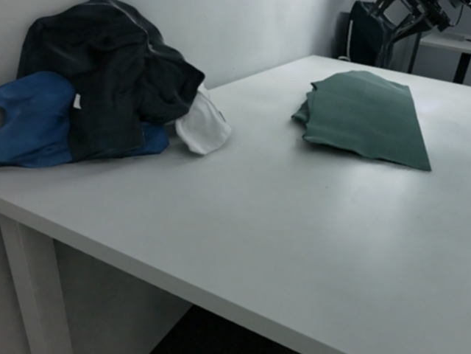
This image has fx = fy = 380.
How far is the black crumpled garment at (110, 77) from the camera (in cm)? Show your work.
Physical span ≈ 21.8 cm
Endpoints: (70, 7), (143, 133)
Apparent span = √((143 − 70)² + (133 − 7)²) = 146 px
Depth = focal length × physical span / apparent span = 380 × 21.8 / 146 = 56.7 cm
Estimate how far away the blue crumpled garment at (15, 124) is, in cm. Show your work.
Physical span ≈ 11.8 cm
Endpoints: (14, 80), (17, 166)
Apparent span = √((17 − 14)² + (166 − 80)²) = 86 px
Depth = focal length × physical span / apparent span = 380 × 11.8 / 86 = 52.1 cm
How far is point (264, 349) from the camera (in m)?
1.16
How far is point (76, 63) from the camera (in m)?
0.54
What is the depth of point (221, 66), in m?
1.03
